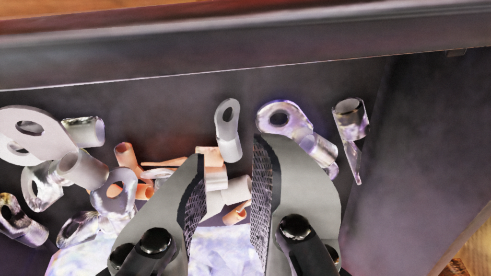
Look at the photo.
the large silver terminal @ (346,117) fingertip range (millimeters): 52
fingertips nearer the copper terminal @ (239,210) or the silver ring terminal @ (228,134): silver ring terminal
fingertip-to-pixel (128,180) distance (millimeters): 53
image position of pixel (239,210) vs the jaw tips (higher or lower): lower
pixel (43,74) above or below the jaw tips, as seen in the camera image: above
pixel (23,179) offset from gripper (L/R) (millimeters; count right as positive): -106
